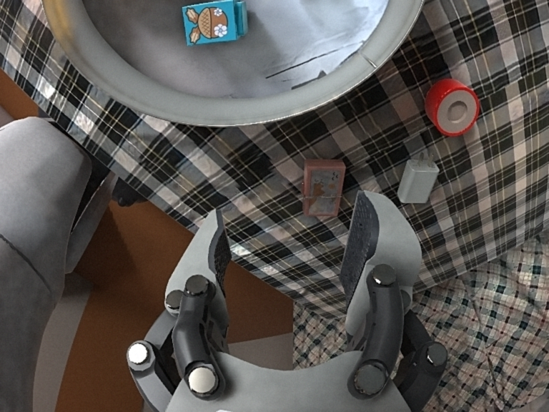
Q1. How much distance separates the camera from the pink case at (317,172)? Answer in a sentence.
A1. The depth is 275 mm.

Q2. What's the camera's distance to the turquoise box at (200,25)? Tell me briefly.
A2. About 157 mm from the camera.

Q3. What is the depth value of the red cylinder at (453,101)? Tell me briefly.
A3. 196 mm, roughly.

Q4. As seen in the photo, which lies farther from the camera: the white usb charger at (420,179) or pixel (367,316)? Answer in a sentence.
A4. My answer is the white usb charger at (420,179).

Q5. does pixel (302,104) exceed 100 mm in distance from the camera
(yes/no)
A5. yes

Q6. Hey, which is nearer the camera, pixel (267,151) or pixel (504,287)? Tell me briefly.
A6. Looks like pixel (267,151).

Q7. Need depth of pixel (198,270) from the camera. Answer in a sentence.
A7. I'd say 98 mm.

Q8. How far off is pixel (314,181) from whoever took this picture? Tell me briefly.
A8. 284 mm from the camera.

